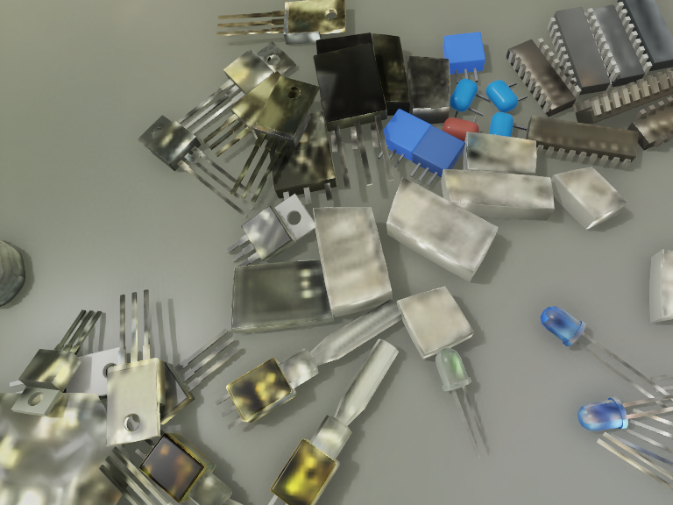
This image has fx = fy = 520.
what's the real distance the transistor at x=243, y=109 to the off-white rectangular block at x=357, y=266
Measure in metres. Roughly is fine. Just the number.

0.06

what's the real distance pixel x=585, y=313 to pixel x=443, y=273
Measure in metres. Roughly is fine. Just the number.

0.03

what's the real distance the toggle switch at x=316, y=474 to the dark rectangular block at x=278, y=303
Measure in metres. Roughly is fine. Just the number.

0.04

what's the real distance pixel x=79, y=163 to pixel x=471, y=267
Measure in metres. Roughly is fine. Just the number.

0.11

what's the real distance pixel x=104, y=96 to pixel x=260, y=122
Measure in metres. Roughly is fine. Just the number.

0.06

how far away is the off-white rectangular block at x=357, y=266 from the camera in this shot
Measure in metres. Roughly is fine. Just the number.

0.12

